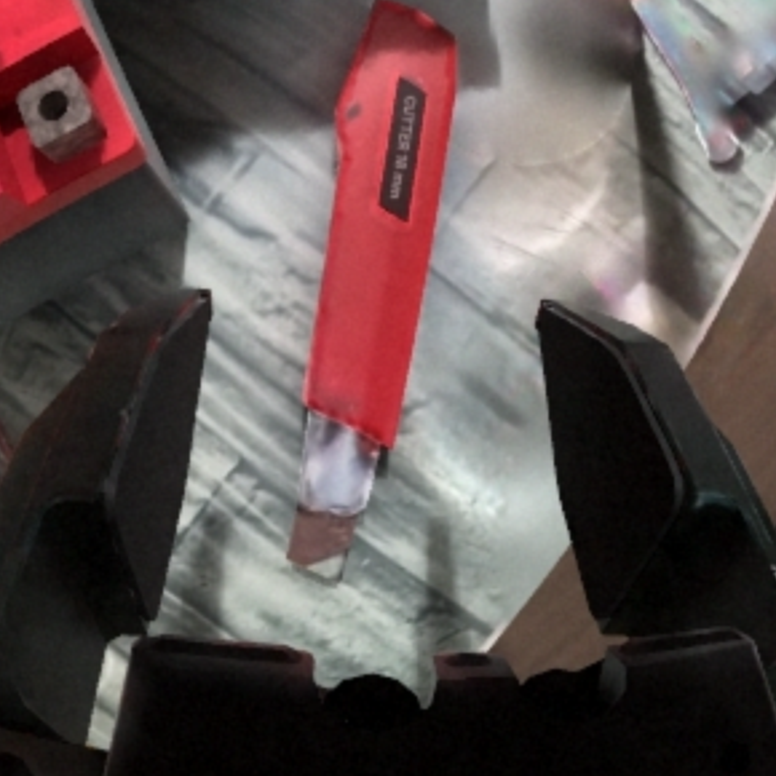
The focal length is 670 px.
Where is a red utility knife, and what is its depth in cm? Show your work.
Location: (375, 252)
Endpoints: (321, 284), (422, 300)
Apparent size = sqrt((422 - 321)^2 + (300 - 284)^2) = 102 px
True size ≈ 2.7 cm
Distance from the camera = focal length * true size / apparent size = 670 * 2.7 / 102 = 17.7 cm
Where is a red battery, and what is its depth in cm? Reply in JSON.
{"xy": [20, 25], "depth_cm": 10.2}
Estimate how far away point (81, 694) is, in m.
0.062
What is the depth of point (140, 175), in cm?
13.0
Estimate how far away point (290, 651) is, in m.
0.031
